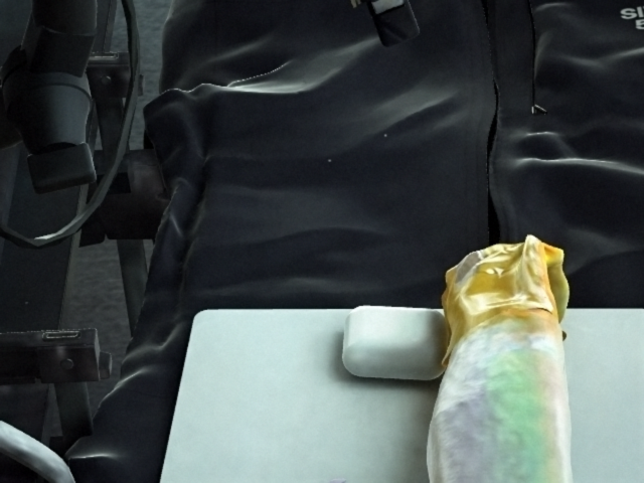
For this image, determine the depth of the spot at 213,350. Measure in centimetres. 135 centimetres
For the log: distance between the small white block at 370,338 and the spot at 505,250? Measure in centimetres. 8 centimetres
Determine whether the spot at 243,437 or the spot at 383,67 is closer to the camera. the spot at 243,437
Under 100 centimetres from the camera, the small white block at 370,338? no
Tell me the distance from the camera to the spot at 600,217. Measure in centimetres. 143 centimetres
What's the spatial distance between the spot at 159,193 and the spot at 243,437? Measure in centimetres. 27 centimetres
